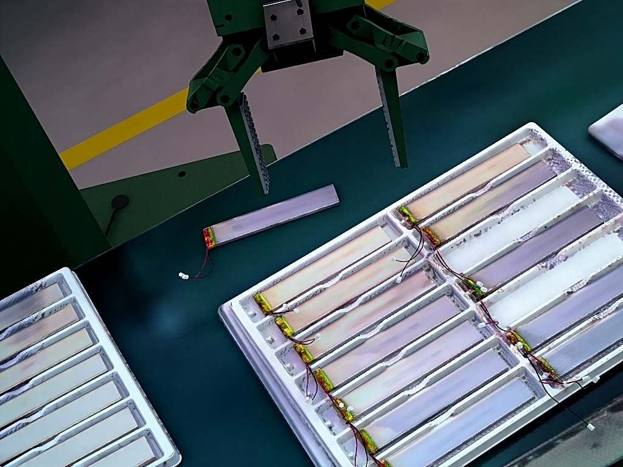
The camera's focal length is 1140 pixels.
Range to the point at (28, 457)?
91.0 cm
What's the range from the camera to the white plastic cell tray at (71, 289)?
102.2 cm
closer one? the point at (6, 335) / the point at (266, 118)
The point at (6, 335)
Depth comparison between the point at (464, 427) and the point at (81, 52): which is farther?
The point at (81, 52)
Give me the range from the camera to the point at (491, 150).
101.0 cm
